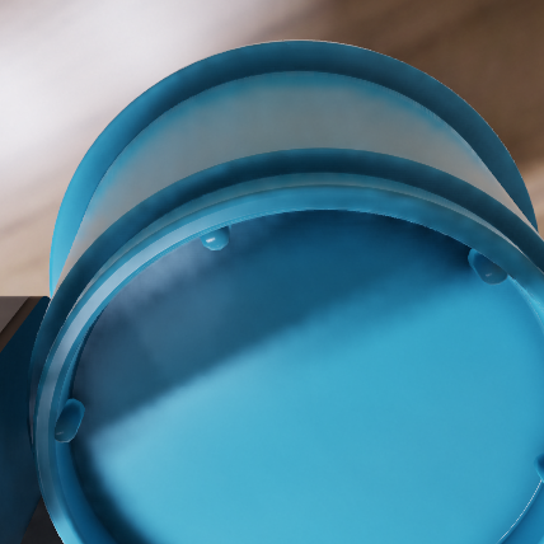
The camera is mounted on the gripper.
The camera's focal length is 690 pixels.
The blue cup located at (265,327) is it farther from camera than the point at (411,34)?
No.
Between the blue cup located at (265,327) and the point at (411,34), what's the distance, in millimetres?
approx 101mm
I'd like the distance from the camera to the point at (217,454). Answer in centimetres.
I'd say 7.3cm.
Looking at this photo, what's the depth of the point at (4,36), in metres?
Looks like 0.151m.
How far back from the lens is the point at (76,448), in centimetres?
It's about 7.2cm away.
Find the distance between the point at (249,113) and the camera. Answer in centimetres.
Around 7.6cm.
